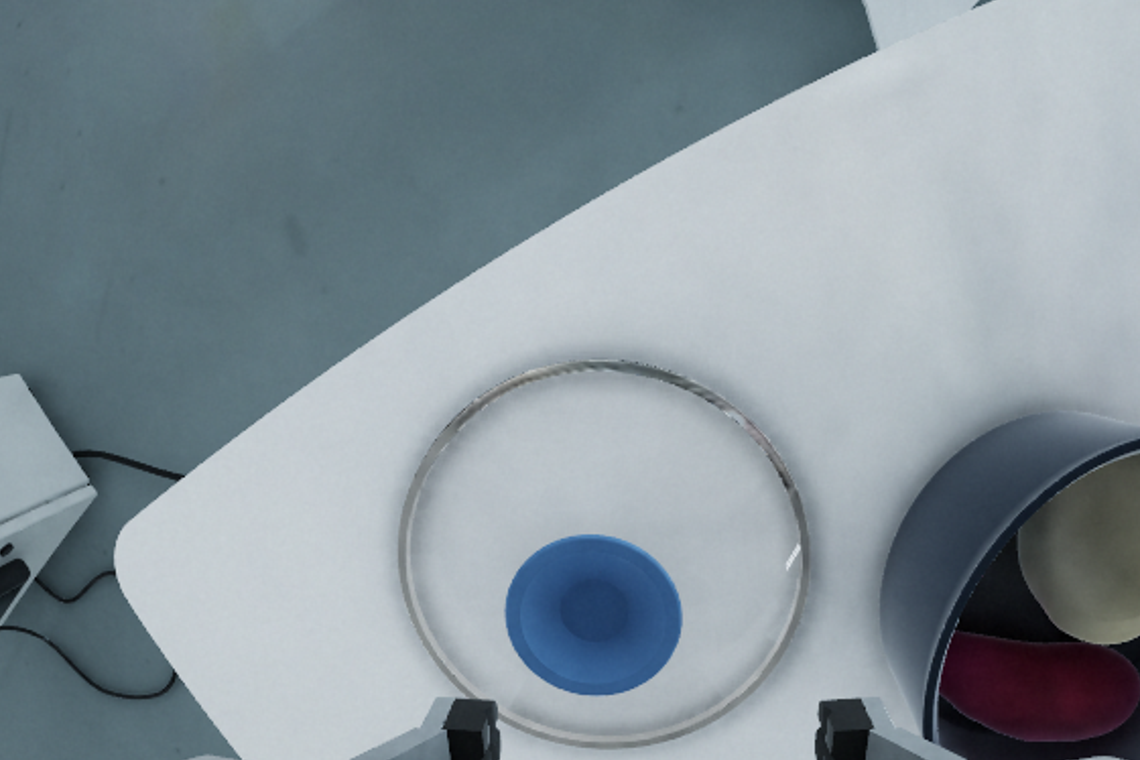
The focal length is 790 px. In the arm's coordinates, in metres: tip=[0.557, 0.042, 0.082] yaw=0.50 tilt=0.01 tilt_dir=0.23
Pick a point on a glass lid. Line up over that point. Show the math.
Glass lid: at (663, 578)
Where the gripper would land: (656, 595)
Offset right in the picture ≈ 0.002 m
Offset up in the picture ≈ 0.007 m
Picture right, in the arm's axes = (cos(yaw), sin(yaw)) = (cos(0.50), sin(0.50)) = (0.878, 0.479)
Picture up, in the arm's axes = (-sin(yaw), cos(yaw)) = (-0.479, 0.878)
Move = offset right × picture right + offset up × picture up = 0.002 × (0.878, 0.479) + 0.007 × (-0.479, 0.878) = (-0.002, 0.007) m
Target = tip + move = (0.557, 0.042) + (-0.002, 0.007) = (0.555, 0.049) m
Distance to move = √((-0.002)² + 0.007²) = 0.007 m
Lined up to begin with (within 0.02 m)? 0.007 < 0.02, so yes
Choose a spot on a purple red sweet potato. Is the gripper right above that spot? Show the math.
Purple red sweet potato: at (1073, 698)
Where the gripper would land: (656, 595)
Offset right in the picture ≈ 0.173 m
Offset up in the picture ≈ -0.057 m
Picture right, in the arm's axes = (cos(yaw), sin(yaw)) = (cos(0.50), sin(0.50)) = (0.878, 0.479)
Picture up, in the arm's axes = (-sin(yaw), cos(yaw)) = (-0.479, 0.878)
Move = offset right × picture right + offset up × picture up = 0.173 × (0.878, 0.479) + (-0.057) × (-0.479, 0.878) = (0.179, 0.033) m
Target = tip + move = (0.557, 0.042) + (0.179, 0.033) = (0.736, 0.075) m
Distance to move = √(0.179² + 0.033²) = 0.182 m
Lined up (within 0.02 m)? 0.182 ≥ 0.02, so no
